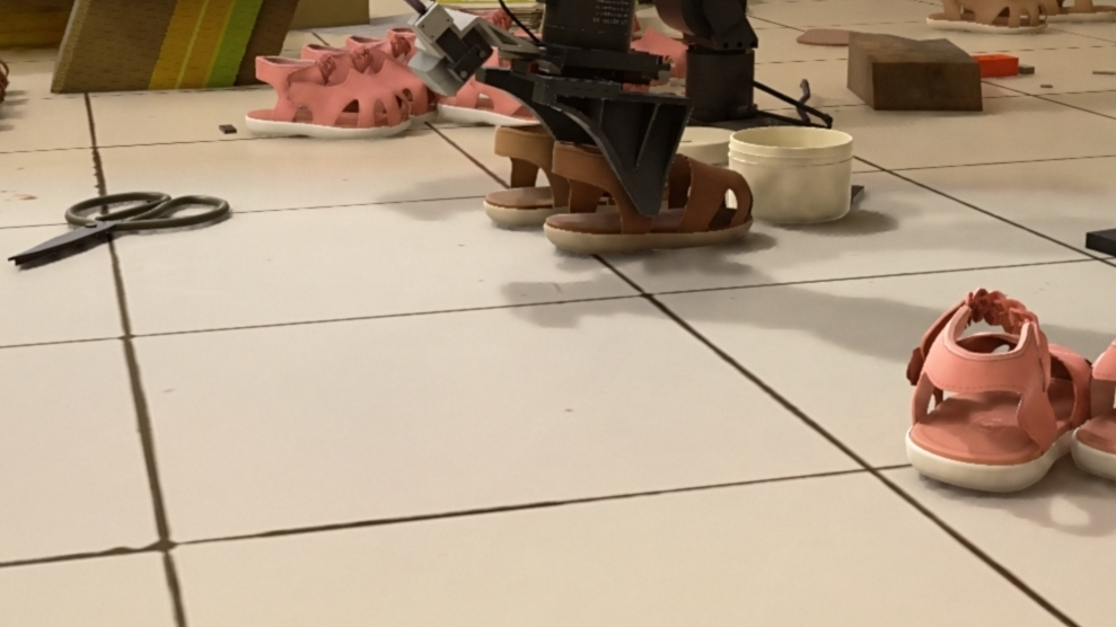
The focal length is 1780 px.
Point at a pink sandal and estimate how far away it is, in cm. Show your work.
Position in the image: (985, 431)
Endpoints: (927, 475), (1045, 335)
Span in pixels = sqrt((1045 - 927)**2 + (475 - 335)**2) = 183 px
True span ~ 8.0 cm
Depth = focal length * true span / span in pixels = 1780 * 8.0 / 183 = 77.8 cm
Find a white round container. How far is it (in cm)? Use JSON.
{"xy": [787, 160], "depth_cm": 121.9}
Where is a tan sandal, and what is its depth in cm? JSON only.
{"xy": [1000, 11], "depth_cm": 222.7}
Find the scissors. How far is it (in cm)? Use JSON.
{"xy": [107, 221], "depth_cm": 123.2}
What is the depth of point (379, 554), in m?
0.695
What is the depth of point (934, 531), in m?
0.709
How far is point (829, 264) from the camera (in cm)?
112.5
